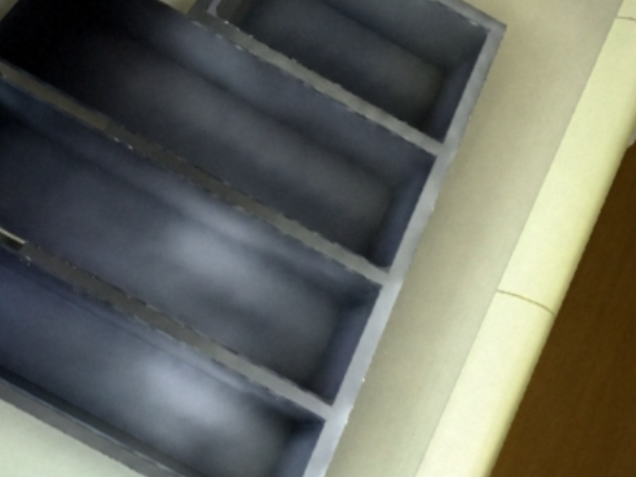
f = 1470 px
In this image, the depth of the spot at pixel (360, 67) is roughly 689mm.
In the real scene, the spot at pixel (164, 439) and the grey caddy at (193, 159) are separated by 127mm, point to point.
From the viewpoint of this photo, the grey caddy at (193, 159) is 666mm away.
